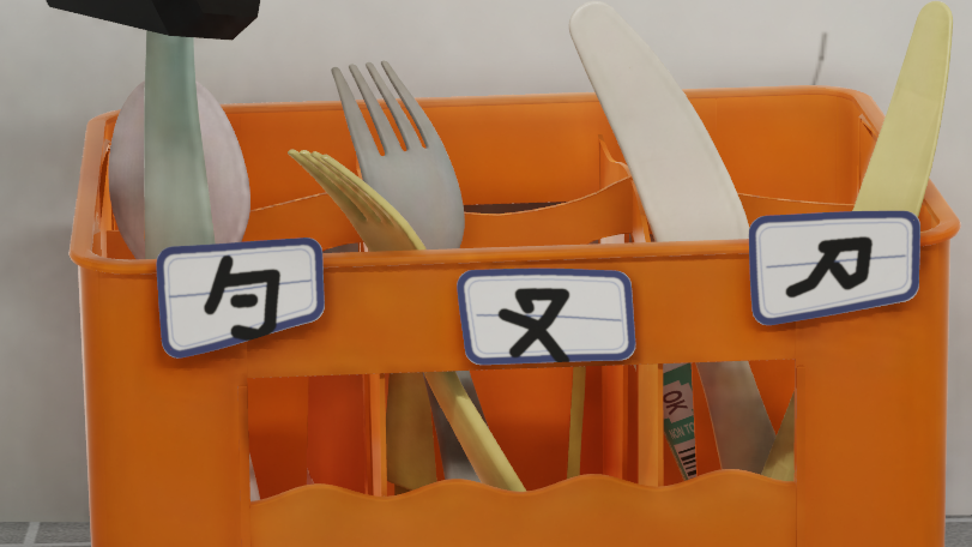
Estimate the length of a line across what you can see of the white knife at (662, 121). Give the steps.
Physical size ≈ 1.9 cm
Edge pixels: (617, 141), (694, 109)
Size in pixels = √((694 − 617)² + (141 − 109)²) = 83 px
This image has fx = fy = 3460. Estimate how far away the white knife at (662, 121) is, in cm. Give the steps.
Depth = focal length × physical size / size in pixels = 3460 × 1.9 / 83 = 79.2 cm
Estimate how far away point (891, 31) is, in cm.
90.6
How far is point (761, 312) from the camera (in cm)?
75.6
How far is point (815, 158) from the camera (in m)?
0.883
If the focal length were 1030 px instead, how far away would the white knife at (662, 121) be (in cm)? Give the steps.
Depth = focal length × physical size / size in pixels = 1030 × 1.9 / 83 = 23.6 cm
